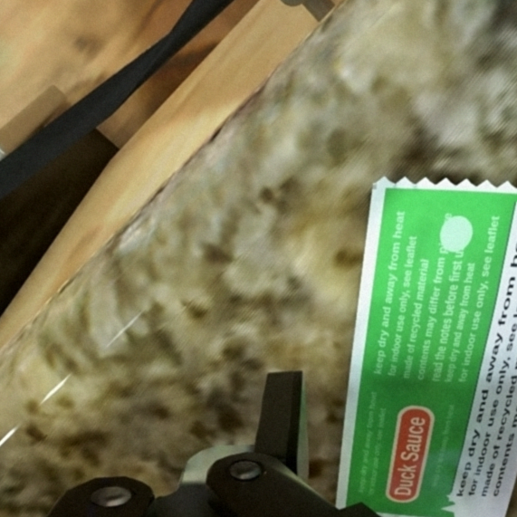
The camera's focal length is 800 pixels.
How far is the spot at pixel (x=48, y=473) beyond where the jaws currently end, along the gripper axis in millimeters?

15

How much farther forward along the gripper's pointing direction is the spot at pixel (x=362, y=417) than the fingertips in millimeters?

8

Side of the spot at pixel (x=48, y=473) with respect to the end effector: left or right?

left

Is the spot at pixel (x=362, y=417) right of the gripper or left of it?

left

